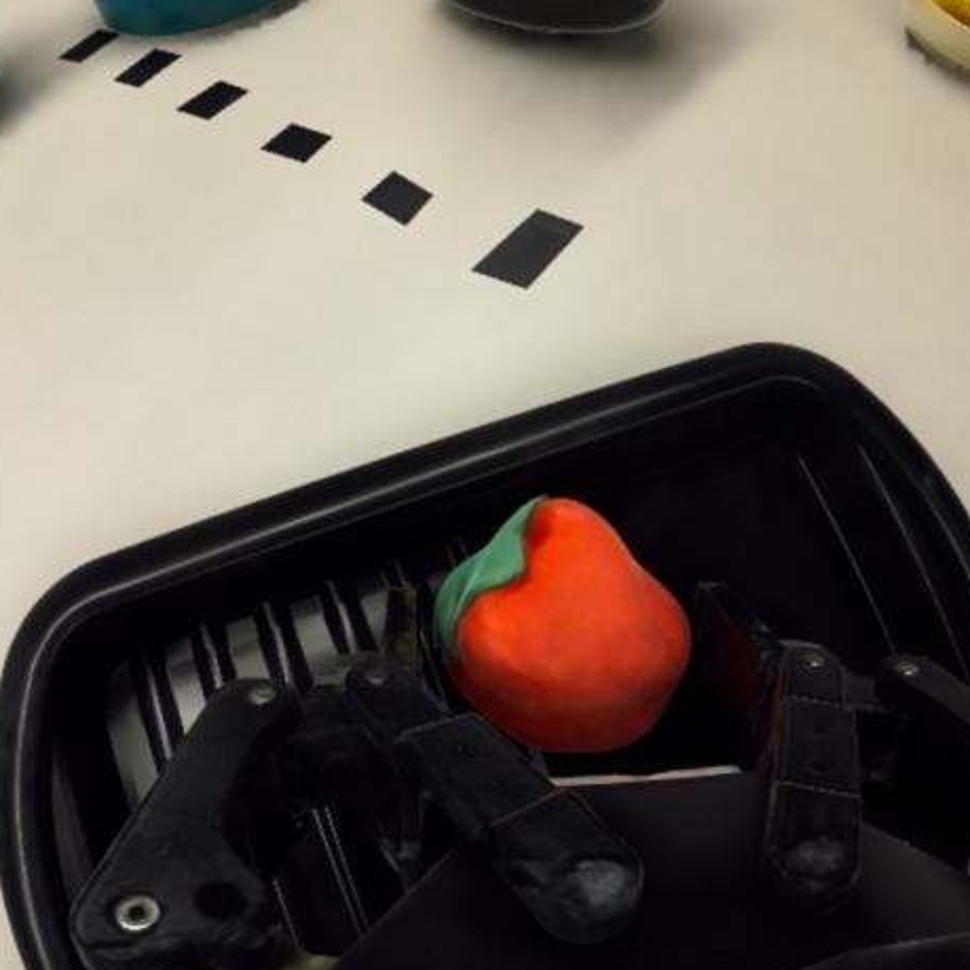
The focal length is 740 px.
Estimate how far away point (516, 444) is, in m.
0.165
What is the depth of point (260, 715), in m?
0.108
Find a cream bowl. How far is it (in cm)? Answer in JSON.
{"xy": [924, 28], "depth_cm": 26.0}
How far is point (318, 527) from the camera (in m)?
0.161
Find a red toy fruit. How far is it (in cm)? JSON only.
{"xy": [569, 681], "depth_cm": 13.1}
